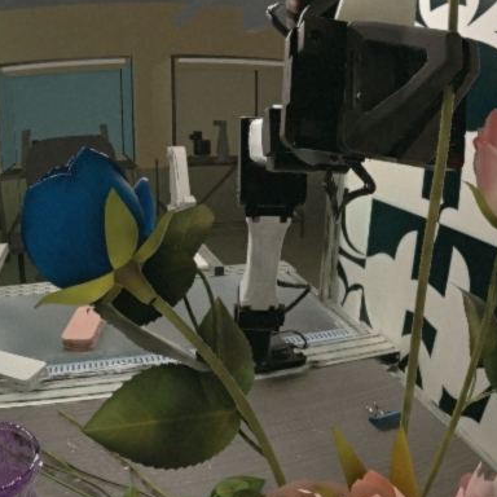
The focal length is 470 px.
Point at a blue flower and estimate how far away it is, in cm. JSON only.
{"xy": [84, 245], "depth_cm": 16.5}
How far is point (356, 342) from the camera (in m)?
0.949
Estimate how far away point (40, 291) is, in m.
1.245
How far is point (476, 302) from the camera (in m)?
0.255
